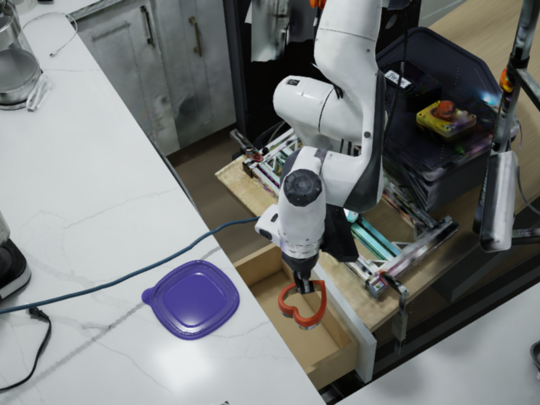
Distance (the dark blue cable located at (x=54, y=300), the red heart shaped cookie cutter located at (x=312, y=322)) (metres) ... 0.51
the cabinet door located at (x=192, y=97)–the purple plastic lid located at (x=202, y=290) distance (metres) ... 1.23
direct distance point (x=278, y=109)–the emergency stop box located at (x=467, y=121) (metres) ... 0.45
